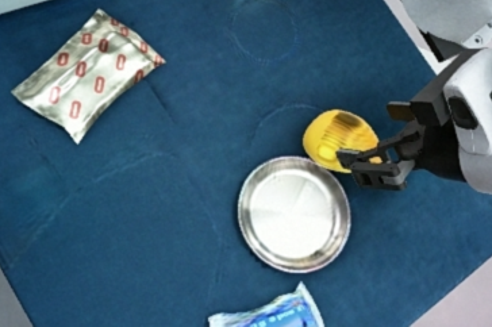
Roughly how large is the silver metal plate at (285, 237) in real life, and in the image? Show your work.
Actual size ≈ 14.2 cm
Opposite edges: (252, 171), (336, 256)
Size in pixels = √((336 - 252)² + (256 - 171)²) = 120 px
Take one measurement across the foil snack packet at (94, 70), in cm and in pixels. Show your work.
Actual size ≈ 14.9 cm
Opposite edges: (45, 117), (135, 32)
Size in pixels = √((135 - 45)² + (117 - 32)²) = 124 px
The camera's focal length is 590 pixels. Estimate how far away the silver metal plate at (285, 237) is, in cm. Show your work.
Depth = focal length × actual size / size in pixels = 590 × 14.2 / 120 = 69.8 cm
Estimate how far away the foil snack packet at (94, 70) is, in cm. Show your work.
Depth = focal length × actual size / size in pixels = 590 × 14.9 / 124 = 70.9 cm
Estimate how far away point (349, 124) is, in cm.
69.5
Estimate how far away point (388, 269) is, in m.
0.728
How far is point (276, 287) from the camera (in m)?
0.678
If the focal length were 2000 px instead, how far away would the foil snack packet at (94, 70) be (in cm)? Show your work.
Depth = focal length × actual size / size in pixels = 2000 × 14.9 / 124 = 240.3 cm
